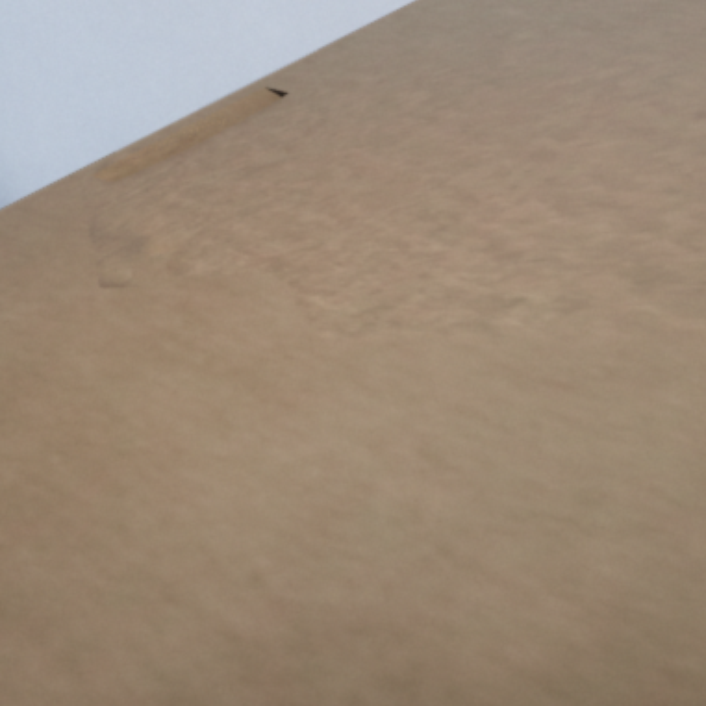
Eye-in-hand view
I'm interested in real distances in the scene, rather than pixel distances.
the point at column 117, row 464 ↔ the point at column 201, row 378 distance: 0.03 m
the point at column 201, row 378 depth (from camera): 0.27 m
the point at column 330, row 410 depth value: 0.26 m
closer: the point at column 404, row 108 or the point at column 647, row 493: The point at column 647, row 493
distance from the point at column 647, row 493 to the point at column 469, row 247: 0.10 m
